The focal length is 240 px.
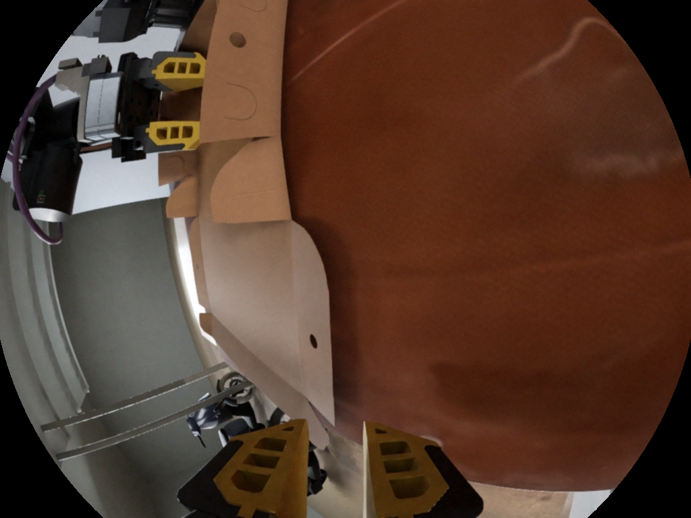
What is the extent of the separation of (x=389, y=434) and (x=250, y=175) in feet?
0.438

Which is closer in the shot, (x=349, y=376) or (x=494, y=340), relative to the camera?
(x=494, y=340)

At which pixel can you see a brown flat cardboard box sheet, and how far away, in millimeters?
(240, 108), 97 millimeters

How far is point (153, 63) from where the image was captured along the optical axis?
4.23 inches

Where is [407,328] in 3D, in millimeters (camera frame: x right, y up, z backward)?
(26, -29, -96)

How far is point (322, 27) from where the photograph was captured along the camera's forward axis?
0.087 m

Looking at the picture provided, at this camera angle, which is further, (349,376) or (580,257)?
(349,376)

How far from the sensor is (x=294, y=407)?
0.165 metres

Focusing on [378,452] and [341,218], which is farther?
[341,218]

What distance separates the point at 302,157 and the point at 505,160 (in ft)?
0.307

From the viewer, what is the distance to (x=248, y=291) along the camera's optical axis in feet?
0.601

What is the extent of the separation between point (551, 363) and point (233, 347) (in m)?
0.269

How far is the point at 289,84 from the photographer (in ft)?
0.369

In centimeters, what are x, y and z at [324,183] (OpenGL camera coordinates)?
(-1.0, 3.5, -11.0)

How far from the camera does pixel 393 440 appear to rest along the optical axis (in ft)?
0.237

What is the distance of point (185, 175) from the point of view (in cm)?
22.5

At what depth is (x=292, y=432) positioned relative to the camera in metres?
0.078

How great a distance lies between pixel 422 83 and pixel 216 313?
0.988ft
